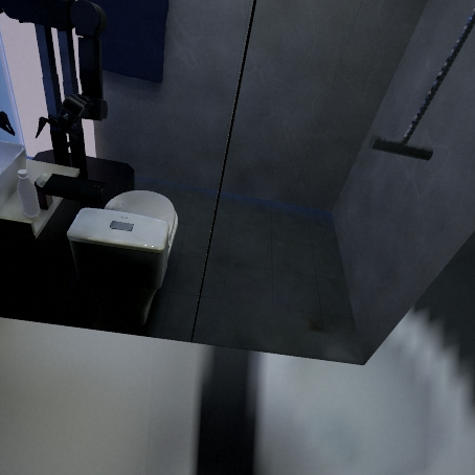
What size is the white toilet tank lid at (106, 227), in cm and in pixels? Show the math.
Real size ≈ 37.3 cm
Edge pixels: (72, 223), (167, 236)
Apparent size = √((167 − 72)² + (236 − 223)²) = 96 px
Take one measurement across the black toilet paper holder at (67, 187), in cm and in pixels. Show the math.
Real size ≈ 19.3 cm
Edge pixels: (45, 183), (102, 193)
Apparent size = √((102 − 45)² + (193 − 183)²) = 58 px
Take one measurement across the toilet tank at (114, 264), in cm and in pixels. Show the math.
Real size ≈ 37.8 cm
Edge pixels: (75, 266), (167, 262)
Apparent size = √((167 − 75)² + (266 − 262)²) = 92 px
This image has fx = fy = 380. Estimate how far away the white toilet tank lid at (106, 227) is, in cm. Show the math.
Distance = focal length × real size ÷ apparent size = 380 × 37.3 ÷ 96 = 147.6 cm
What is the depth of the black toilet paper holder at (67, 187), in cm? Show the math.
Distance = focal length × real size ÷ apparent size = 380 × 19.3 ÷ 58 = 126.4 cm
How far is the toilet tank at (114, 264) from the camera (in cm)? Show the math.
Distance = focal length × real size ÷ apparent size = 380 × 37.8 ÷ 92 = 156.1 cm
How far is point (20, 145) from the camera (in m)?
1.628
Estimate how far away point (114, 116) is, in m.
2.546
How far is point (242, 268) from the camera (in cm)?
240.4
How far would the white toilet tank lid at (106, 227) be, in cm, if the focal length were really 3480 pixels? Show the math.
Distance = focal length × real size ÷ apparent size = 3480 × 37.3 ÷ 96 = 1352.1 cm
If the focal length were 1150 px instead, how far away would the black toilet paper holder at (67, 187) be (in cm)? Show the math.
Distance = focal length × real size ÷ apparent size = 1150 × 19.3 ÷ 58 = 382.7 cm
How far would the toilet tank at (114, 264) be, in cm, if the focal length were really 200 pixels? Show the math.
Distance = focal length × real size ÷ apparent size = 200 × 37.8 ÷ 92 = 82.2 cm
